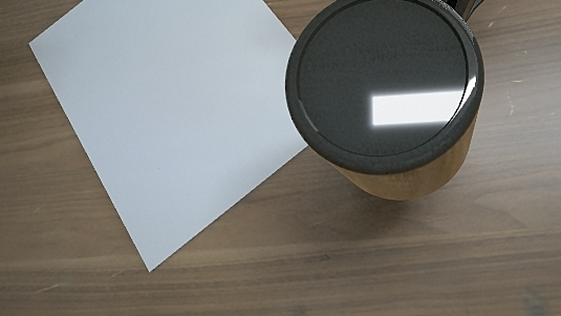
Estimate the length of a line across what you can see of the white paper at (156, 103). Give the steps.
Real size: about 21.5 cm
Edge pixels: (89, 157), (272, 12)
Apparent size = sqrt((272 - 89)^2 + (157 - 12)^2) = 233 px
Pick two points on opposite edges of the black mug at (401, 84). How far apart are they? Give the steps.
Real size: about 8.8 cm
Edge pixels: (287, 107), (484, 69)
Apparent size = sqrt((484 - 287)^2 + (107 - 69)^2) = 201 px
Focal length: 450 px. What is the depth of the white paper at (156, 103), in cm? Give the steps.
Distance = focal length * real size / apparent size = 450 * 21.5 / 233 = 41.5 cm
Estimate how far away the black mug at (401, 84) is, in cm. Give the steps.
Distance = focal length * real size / apparent size = 450 * 8.8 / 201 = 19.7 cm
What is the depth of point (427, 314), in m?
0.326
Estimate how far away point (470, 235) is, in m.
0.335
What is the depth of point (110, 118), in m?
0.424
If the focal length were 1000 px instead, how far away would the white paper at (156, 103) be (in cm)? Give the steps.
Distance = focal length * real size / apparent size = 1000 * 21.5 / 233 = 92.3 cm
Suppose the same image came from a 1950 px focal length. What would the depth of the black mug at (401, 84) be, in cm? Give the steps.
Distance = focal length * real size / apparent size = 1950 * 8.8 / 201 = 85.4 cm
